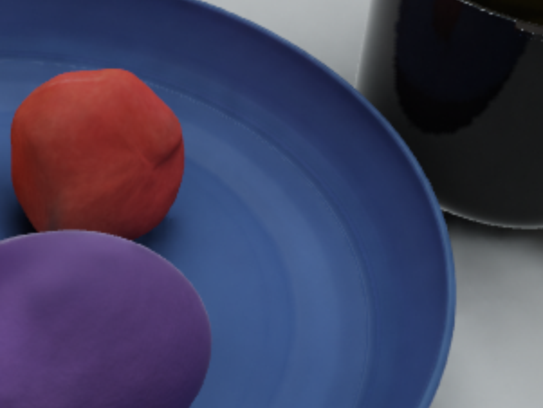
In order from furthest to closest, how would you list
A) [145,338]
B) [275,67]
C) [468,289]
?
[275,67]
[468,289]
[145,338]

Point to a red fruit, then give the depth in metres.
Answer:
(80,152), 0.301 metres

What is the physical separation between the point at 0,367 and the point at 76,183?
3.55 inches

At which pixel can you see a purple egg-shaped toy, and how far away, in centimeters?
[73, 392], 22.6 centimeters

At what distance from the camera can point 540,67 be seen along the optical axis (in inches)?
12.50

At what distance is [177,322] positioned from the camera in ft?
0.805

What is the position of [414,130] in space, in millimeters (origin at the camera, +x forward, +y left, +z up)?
(353, -46, 23)

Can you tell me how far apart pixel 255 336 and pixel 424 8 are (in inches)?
4.34

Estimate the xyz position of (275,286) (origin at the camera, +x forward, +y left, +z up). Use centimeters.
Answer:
(32.9, -0.1, -2.5)

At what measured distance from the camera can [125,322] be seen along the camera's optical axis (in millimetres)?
234

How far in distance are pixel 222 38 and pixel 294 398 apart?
14.0cm

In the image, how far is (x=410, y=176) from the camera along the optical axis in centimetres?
33.0

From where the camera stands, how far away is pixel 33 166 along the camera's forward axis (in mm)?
304

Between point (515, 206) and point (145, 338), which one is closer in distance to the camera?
point (145, 338)

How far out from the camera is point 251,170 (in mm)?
364

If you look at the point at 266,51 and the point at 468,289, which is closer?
the point at 468,289

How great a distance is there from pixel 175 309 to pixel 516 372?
12.6 centimetres

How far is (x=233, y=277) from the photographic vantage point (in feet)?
1.078

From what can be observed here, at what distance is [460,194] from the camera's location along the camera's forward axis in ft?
1.167
